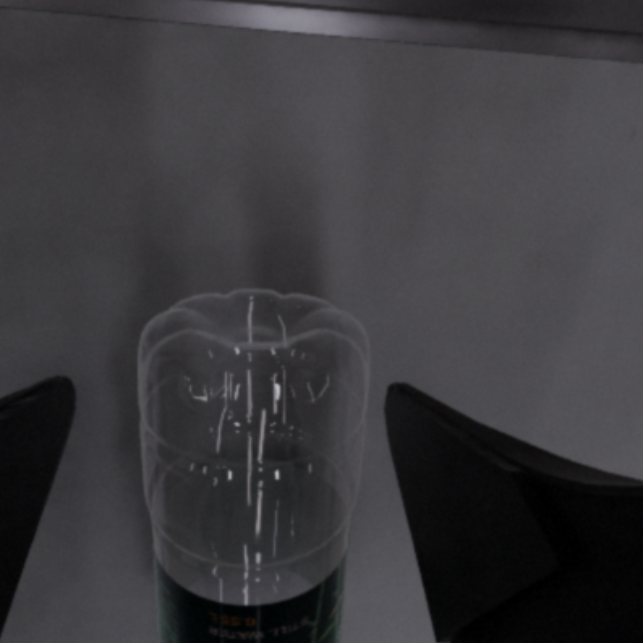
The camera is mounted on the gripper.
Q: lateral offset of pixel (624,391) from the end effector's fingertips. I need it in millimeters.
Measured sideways from the fingers, the position of pixel (624,391) is 166 mm right.
Could you tell me how far to the left or right pixel (17,10) is from the fingers? I need it in millimeters.
The arm's lateral step to align the jaws with pixel (17,10) is 52 mm left.
What forward advance puts the fingertips level with pixel (17,10)? I need it in millimeters.
Measured along the approach axis, the fingertips are short of pixel (17,10) by 65 mm.
In the approach direction, what's the distance between the fingertips and pixel (624,391)? I need it in millimeters.
Depth-wise, along the approach, pixel (624,391) lies in front of the fingers by 34 mm.
